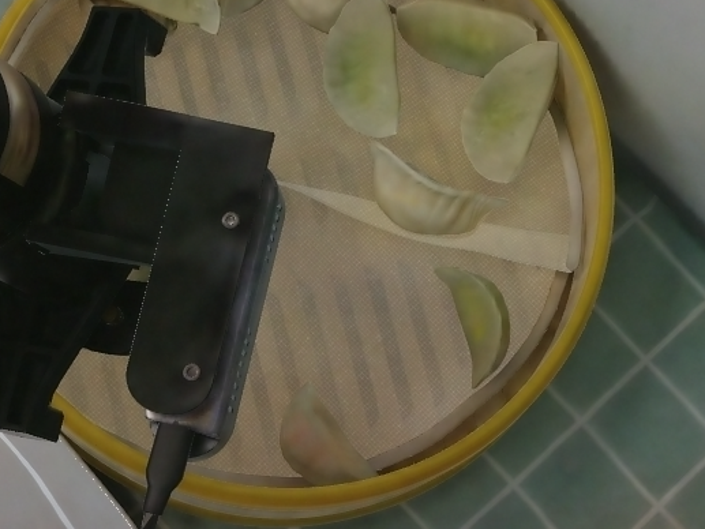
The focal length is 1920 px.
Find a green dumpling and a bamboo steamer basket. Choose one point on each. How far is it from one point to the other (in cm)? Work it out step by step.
Green dumpling: at (483, 299), depth ≈ 75.9 cm
Bamboo steamer basket: at (303, 507), depth ≈ 71.3 cm
Gap across the image ≈ 10.2 cm
Depth gap = 75.9 - 71.3 = 4.6 cm
Total distance = √(gap across the image² + depth gap²) = √(10.2² + 4.6²) = 11.2 cm
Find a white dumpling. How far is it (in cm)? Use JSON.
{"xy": [408, 206], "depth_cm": 76.8}
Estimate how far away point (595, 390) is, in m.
0.80
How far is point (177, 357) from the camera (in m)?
0.54
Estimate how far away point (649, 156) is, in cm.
82.7
